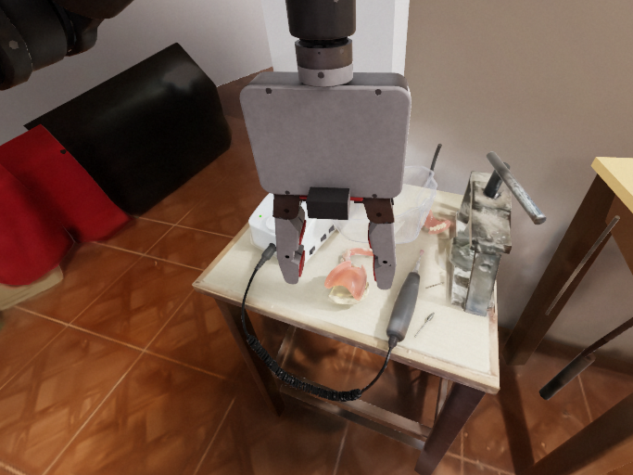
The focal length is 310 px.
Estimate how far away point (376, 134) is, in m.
0.269
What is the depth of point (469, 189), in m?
0.545
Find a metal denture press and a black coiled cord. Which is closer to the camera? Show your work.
Metal denture press: at (486, 238), depth: about 40.1 cm
Black coiled cord: at (287, 378), depth: about 49.3 cm
Depths: 40.1 < 49.3
Closer to the camera: metal denture press
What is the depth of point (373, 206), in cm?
32.2
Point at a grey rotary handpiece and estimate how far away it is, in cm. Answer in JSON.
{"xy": [394, 327], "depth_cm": 41.0}
